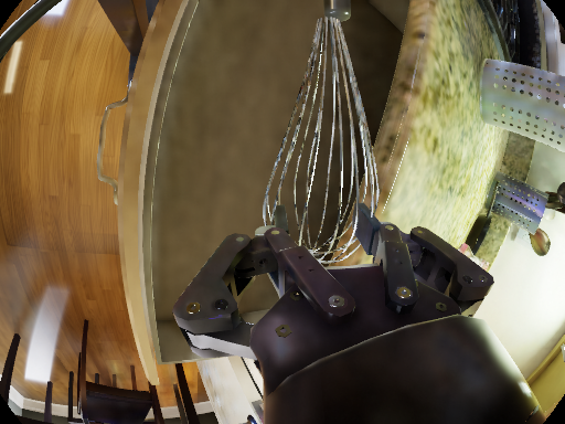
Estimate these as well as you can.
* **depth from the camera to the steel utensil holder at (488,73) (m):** 0.209
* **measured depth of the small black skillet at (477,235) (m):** 0.445
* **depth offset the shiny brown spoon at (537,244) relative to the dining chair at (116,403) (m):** -0.349
